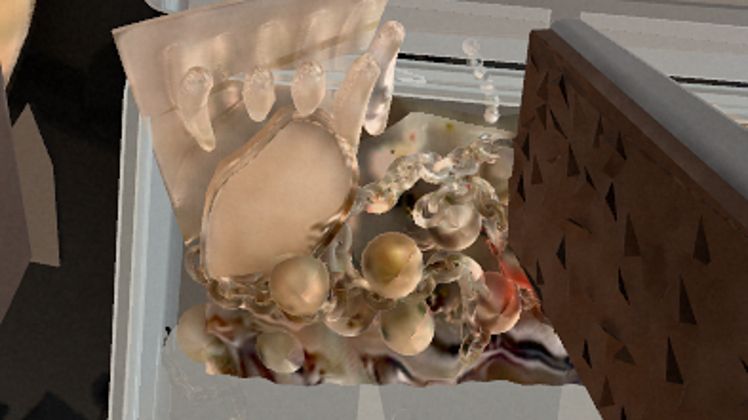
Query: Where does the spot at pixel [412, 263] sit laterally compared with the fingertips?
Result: 2.3 cm to the right.
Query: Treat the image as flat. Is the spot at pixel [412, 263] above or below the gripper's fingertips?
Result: Below.
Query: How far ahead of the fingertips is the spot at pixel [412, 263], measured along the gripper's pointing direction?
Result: 3.3 cm.
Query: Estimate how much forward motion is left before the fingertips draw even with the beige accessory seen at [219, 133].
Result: 3.8 cm.
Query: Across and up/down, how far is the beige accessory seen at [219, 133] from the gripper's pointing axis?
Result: 0.7 cm to the left and 1.5 cm down.
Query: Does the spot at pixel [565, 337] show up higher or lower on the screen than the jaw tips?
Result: Lower.
